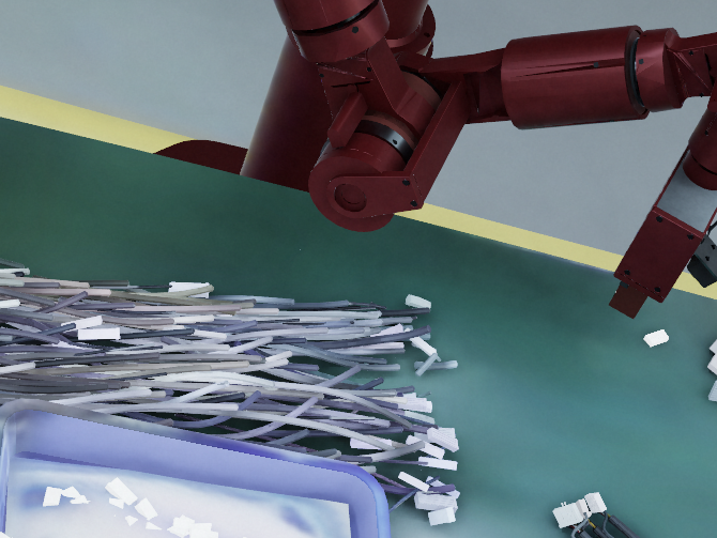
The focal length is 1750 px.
pixel (131, 157) depth value: 4.6 ft
true distance pixel (131, 157) to pixel (311, 364): 0.8 ft
Distance (pixel (127, 158), pixel (140, 187)): 0.1 ft
pixel (127, 158) depth estimate: 4.6 ft
front-most of pixel (270, 133), pixel (140, 187): pixel (140, 187)
pixel (285, 419) range from camera: 4.0 ft
pixel (291, 485) depth: 4.0 ft
camera depth of pixel (311, 364): 4.3 ft
